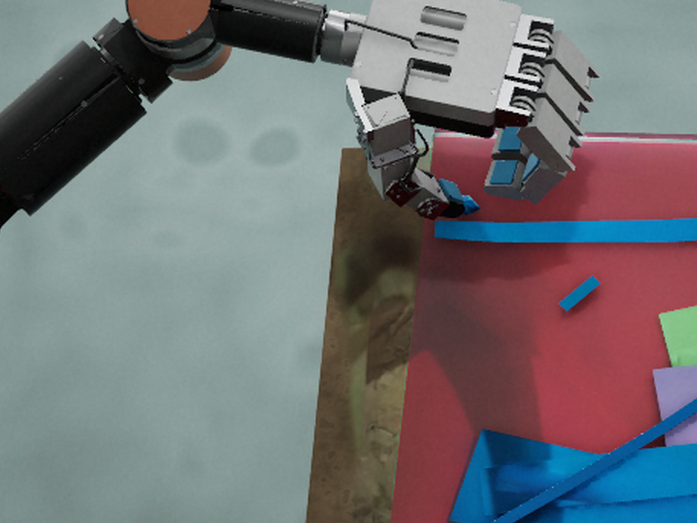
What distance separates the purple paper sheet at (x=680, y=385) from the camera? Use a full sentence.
The purple paper sheet at (x=680, y=385) has a depth from the camera of 2.64m.
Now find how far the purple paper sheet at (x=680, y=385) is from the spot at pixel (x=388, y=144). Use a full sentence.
The Euclidean distance from the spot at pixel (x=388, y=144) to the purple paper sheet at (x=680, y=385) measures 0.29m.
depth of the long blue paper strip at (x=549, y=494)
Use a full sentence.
The long blue paper strip at (x=549, y=494) is at a depth of 2.59m.
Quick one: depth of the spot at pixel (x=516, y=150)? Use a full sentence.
From the viewpoint of this photo, the spot at pixel (x=516, y=150) is 2.72m away.
